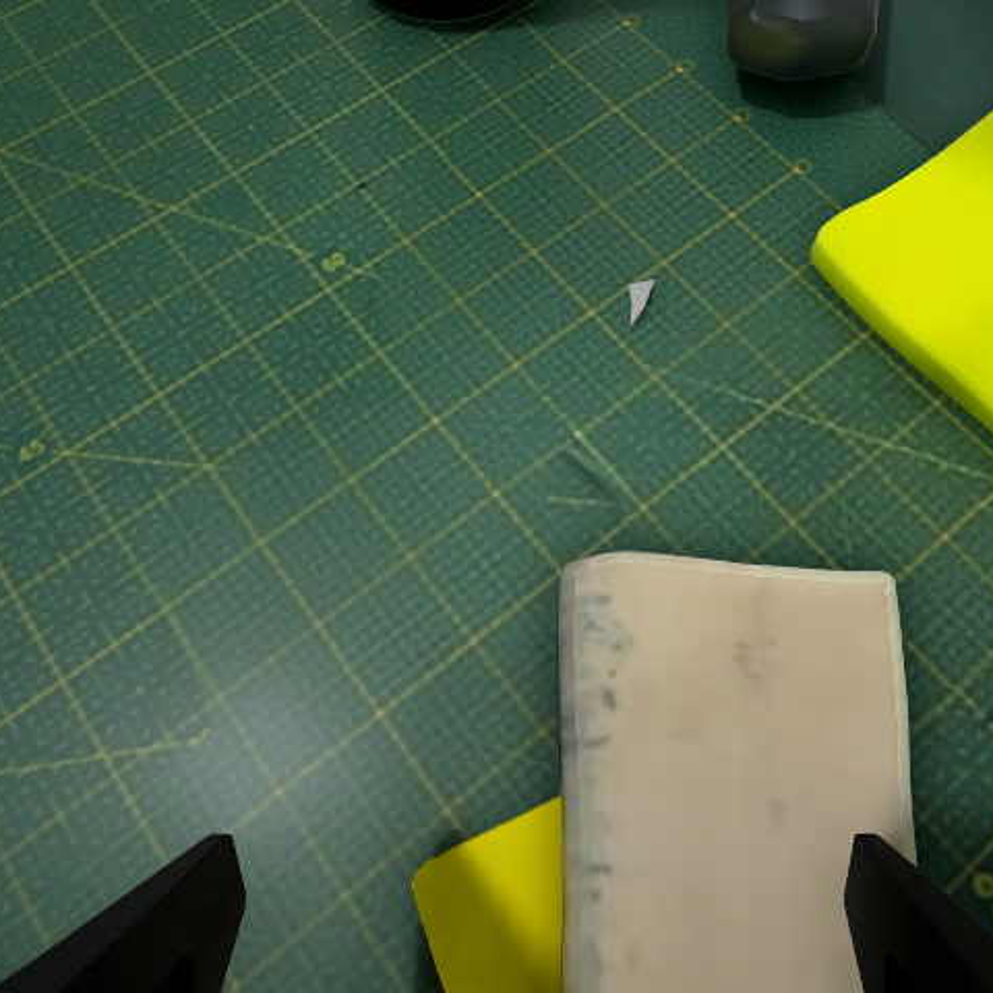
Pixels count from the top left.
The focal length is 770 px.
Q: tcp to the spot at pixel column 373, row 332 along the approach axis, how far
[mm]
A: Roughly 122 mm
Q: Would you need to slide right to line up with the spot at pixel column 946, row 121? (yes/no)
A: Yes
Q: In the gripper frame, what is the left/right and up/down move toward the spot at pixel column 373, row 332 (mm)?
A: Left: 50 mm, up: 54 mm
Q: how far is the spot at pixel column 234, row 383 off the gripper centerline, left or right (mm)?
A: Left: 84 mm
Q: In the wrist cam view, is the spot at pixel column 946, row 121 up or down from where the gripper points, and by how much (mm)?
A: Up: 107 mm
